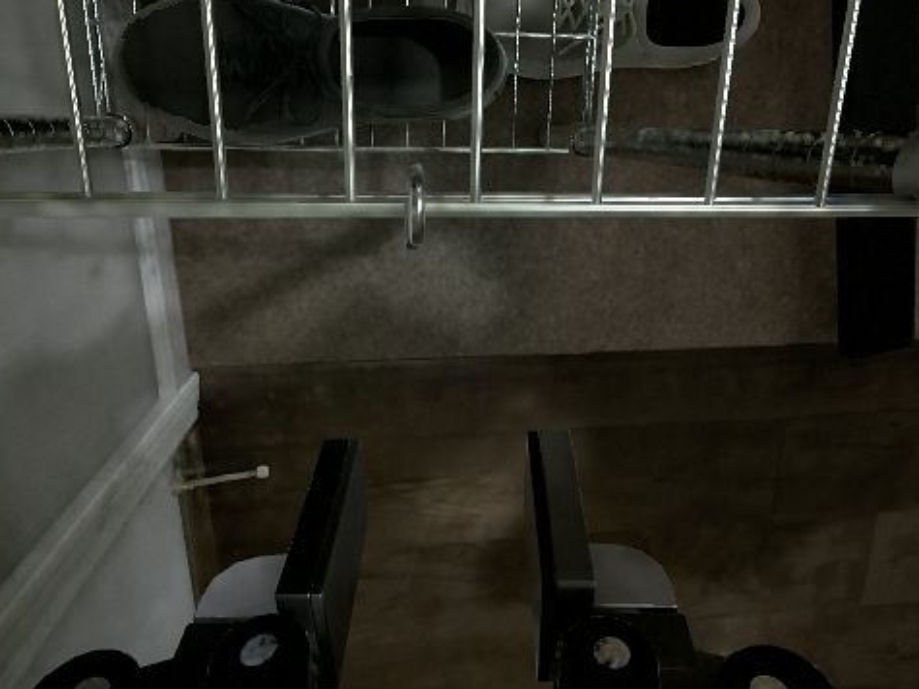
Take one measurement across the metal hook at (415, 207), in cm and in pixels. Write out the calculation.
Real size ≈ 2.2 cm
Edges: (415, 161), (415, 249)
Size in pixels = 249 - 161 = 88 px
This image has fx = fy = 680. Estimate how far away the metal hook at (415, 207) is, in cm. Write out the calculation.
Distance from the camera = focal length × real size / size in pixels = 680 × 2.2 / 88 = 17.0 cm
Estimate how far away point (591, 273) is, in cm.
78.1
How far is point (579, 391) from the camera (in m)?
0.832
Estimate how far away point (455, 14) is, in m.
0.461
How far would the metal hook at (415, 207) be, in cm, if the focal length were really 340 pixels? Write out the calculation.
Distance from the camera = focal length × real size / size in pixels = 340 × 2.2 / 88 = 8.5 cm
